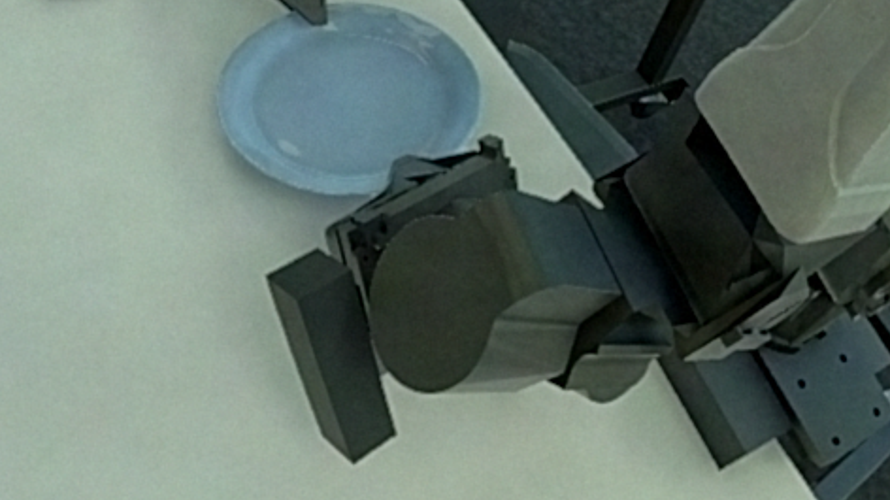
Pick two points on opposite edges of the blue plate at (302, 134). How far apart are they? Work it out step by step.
Physical span ≈ 17.4 cm
Edges: (216, 98), (482, 98)
Span in pixels = 482 - 216 = 266 px
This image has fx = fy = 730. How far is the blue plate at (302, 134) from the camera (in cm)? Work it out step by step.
Distance from the camera = focal length * physical span / span in pixels = 730 * 17.4 / 266 = 47.8 cm
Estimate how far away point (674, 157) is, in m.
0.256
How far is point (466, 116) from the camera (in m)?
0.465
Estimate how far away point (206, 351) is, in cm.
37.0
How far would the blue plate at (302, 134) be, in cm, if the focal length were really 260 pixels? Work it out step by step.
Distance from the camera = focal length * physical span / span in pixels = 260 * 17.4 / 266 = 17.0 cm
